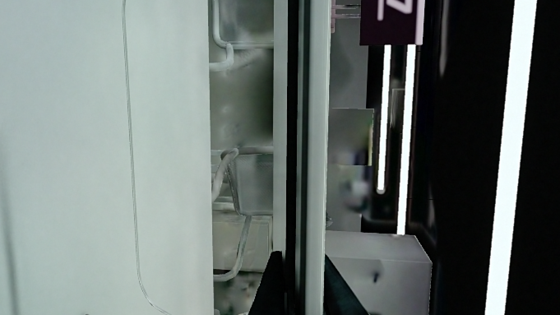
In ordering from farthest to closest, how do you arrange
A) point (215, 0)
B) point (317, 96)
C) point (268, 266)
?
point (215, 0) → point (268, 266) → point (317, 96)

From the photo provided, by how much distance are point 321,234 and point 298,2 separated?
0.133 ft

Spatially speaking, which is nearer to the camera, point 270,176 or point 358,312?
point 358,312

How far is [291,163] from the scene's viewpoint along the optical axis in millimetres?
75

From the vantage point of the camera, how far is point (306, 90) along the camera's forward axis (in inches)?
2.51

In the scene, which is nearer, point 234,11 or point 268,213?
point 234,11

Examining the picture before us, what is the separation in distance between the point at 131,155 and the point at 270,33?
140.3 cm

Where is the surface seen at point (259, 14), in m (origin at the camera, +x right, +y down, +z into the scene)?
(-0.082, -0.571, 1.594)

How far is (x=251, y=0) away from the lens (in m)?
1.58

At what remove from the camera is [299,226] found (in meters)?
0.07

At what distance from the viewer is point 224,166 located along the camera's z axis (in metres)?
1.41

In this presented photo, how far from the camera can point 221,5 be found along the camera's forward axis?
1.59m

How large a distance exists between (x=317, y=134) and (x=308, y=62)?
0.037 ft

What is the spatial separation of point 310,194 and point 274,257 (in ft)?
0.11

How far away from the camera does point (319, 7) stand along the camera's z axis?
0.06m

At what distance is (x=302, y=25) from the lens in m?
0.06

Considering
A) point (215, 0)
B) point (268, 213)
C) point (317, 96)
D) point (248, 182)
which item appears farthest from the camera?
point (268, 213)

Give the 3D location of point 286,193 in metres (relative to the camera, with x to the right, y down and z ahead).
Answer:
(0.001, 0.007, 0.076)

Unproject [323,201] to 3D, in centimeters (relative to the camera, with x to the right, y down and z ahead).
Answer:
(0.7, 0.7, 6.7)

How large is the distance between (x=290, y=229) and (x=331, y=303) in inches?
0.62

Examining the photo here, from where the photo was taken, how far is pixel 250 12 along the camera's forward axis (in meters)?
1.59

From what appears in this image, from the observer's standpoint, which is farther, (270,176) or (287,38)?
(270,176)

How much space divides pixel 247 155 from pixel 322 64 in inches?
59.05
